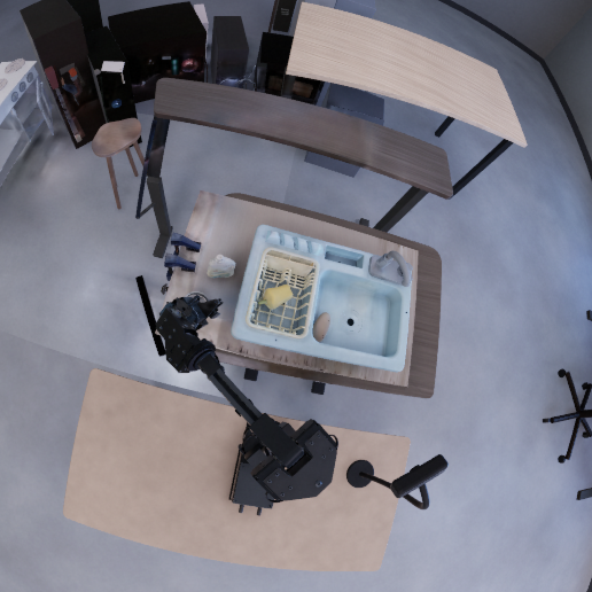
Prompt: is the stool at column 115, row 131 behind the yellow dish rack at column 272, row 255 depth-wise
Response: Yes

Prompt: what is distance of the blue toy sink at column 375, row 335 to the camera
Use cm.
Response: Looks like 82.1 cm.

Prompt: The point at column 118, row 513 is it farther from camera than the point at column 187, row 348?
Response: Yes

